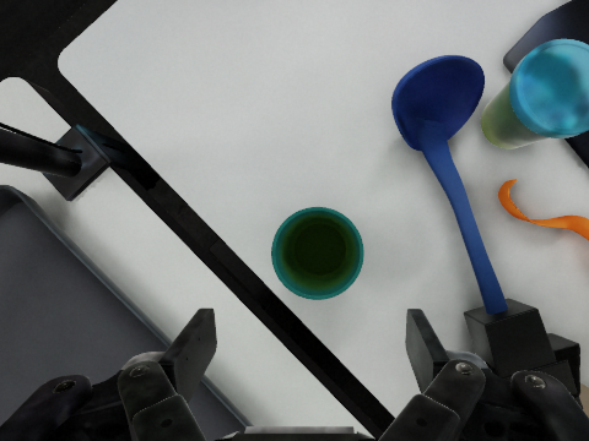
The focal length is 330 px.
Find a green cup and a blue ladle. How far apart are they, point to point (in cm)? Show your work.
Green cup: pixel (328, 268), depth ≈ 30.7 cm
Blue ladle: pixel (447, 98), depth ≈ 29.5 cm
Difference in the image plane ≈ 18.8 cm
Depth difference = 30.7 − 29.5 = 1.2 cm
Distance = √(difference in the image plane² + depth difference²) = √(18.8² + 1.2²) = 18.8 cm
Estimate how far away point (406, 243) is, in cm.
31.2
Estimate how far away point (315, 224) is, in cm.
30.8
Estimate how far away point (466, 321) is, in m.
0.303
